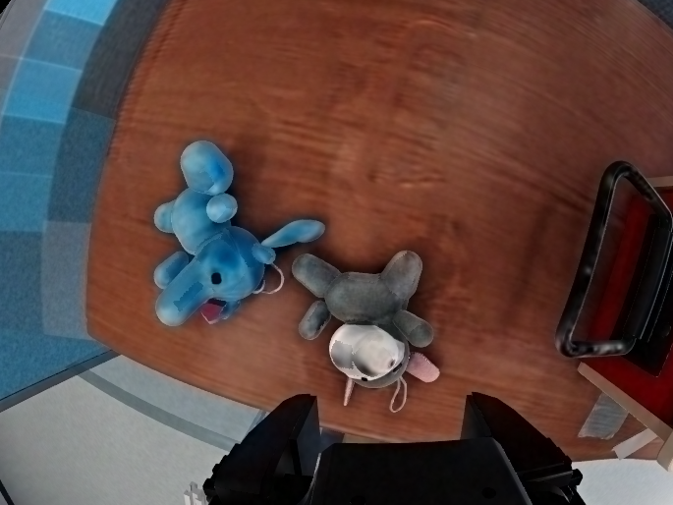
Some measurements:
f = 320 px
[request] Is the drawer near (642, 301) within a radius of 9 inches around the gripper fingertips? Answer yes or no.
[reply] Yes
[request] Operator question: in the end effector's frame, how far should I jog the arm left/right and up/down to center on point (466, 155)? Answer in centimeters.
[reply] Go 4.2 centimeters to the right and 10.6 centimeters up.
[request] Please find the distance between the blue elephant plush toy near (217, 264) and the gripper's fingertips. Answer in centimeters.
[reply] Estimated at 9.5 centimeters.
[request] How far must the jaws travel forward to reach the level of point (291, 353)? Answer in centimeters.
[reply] About 6.4 centimeters.
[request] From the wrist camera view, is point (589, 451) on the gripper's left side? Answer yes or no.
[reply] No
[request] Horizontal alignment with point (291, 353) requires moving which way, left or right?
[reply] I'm going with left.
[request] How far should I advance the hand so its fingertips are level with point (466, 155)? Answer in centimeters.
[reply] About 6.4 centimeters, forward only.
